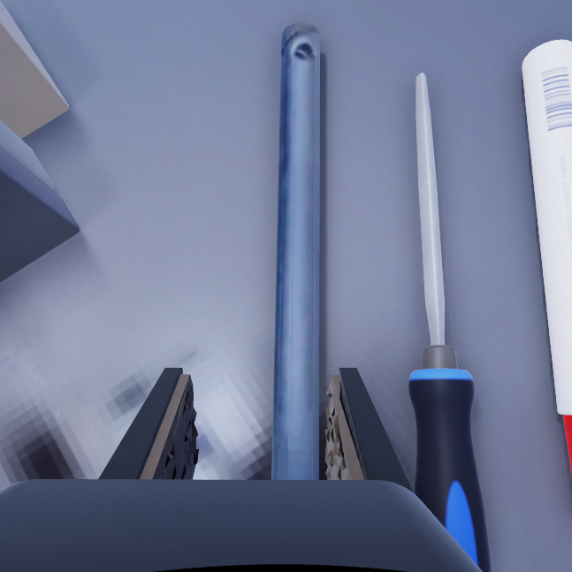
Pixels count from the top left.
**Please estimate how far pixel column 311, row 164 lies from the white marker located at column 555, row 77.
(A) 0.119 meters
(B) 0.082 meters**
B

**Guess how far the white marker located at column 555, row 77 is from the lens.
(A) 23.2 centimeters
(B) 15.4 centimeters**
B

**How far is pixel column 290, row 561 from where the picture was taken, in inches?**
0.6 inches

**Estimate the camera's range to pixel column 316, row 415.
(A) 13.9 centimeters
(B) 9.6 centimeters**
A

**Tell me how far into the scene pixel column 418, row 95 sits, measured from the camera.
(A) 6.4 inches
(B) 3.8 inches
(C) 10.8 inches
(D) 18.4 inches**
A

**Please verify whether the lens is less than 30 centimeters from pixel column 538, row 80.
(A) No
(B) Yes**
B

